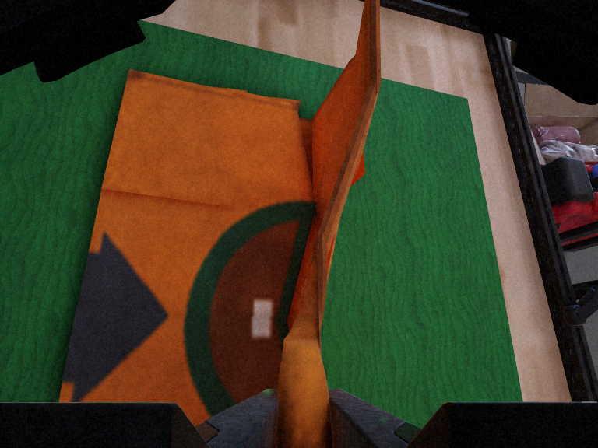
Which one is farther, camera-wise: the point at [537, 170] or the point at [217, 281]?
The farther one is the point at [537, 170].
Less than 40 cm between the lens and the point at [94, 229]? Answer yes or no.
yes
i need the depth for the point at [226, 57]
Approximately 31 cm.
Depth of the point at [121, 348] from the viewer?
Around 21 cm.
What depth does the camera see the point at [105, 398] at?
I'd estimate 20 cm.
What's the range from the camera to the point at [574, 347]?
Close to 40 cm.
